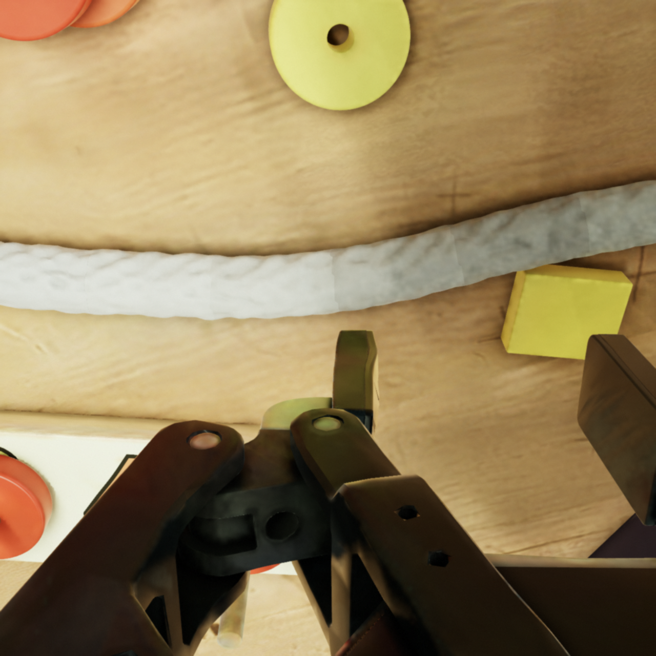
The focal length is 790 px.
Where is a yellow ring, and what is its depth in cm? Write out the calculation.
Location: (294, 52)
Endpoints: (272, 55), (407, 55)
Size in pixels = 407 - 272 = 135 px
Actual size ≈ 3.5 cm
Distance = focal length × actual size / size in pixels = 790 × 3.5 / 135 = 20.5 cm
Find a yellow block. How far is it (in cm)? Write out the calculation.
Location: (565, 311)
Endpoints: (508, 306), (622, 317)
Size in pixels = √((622 - 508)² + (317 - 306)²) = 115 px
Actual size ≈ 3.3 cm
Distance = focal length × actual size / size in pixels = 790 × 3.3 / 115 = 22.7 cm
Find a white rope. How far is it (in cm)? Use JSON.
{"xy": [357, 266], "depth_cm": 22.3}
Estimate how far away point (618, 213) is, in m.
0.21
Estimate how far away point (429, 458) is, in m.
0.27
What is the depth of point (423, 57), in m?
0.21
